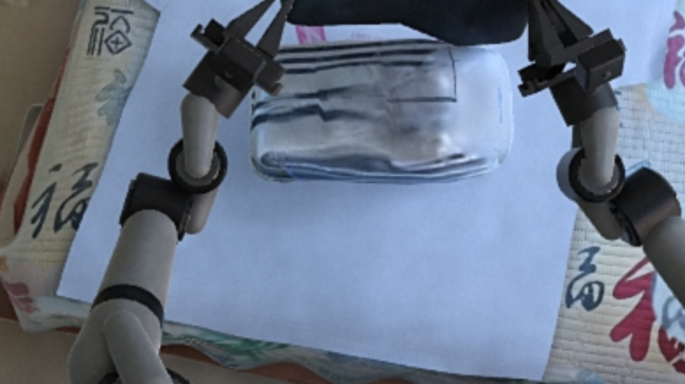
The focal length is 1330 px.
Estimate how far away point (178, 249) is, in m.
1.54
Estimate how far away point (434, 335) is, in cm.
156.9
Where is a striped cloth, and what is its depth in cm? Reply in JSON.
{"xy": [331, 115], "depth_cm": 146.7}
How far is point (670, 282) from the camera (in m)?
1.29
